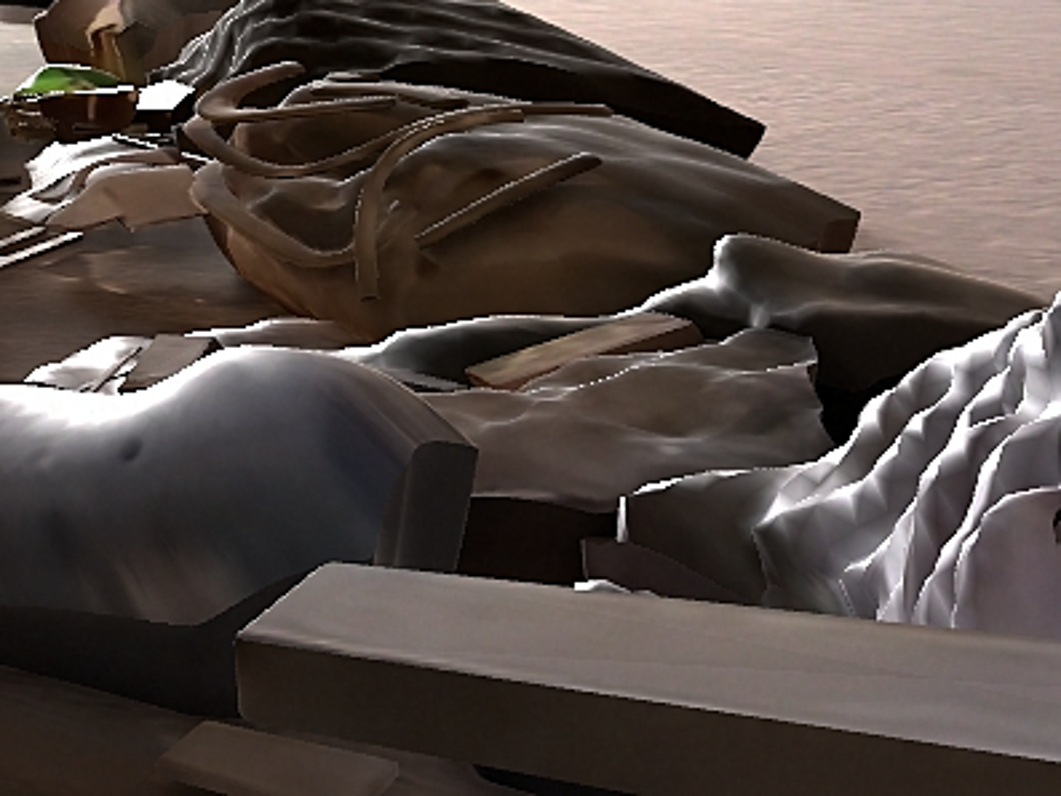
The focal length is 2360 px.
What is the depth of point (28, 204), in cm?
114.6
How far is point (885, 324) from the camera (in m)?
0.753
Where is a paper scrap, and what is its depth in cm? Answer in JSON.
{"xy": [132, 209], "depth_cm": 100.0}
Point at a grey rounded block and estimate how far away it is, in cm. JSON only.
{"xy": [161, 490], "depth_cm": 60.1}
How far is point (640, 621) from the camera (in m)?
0.378
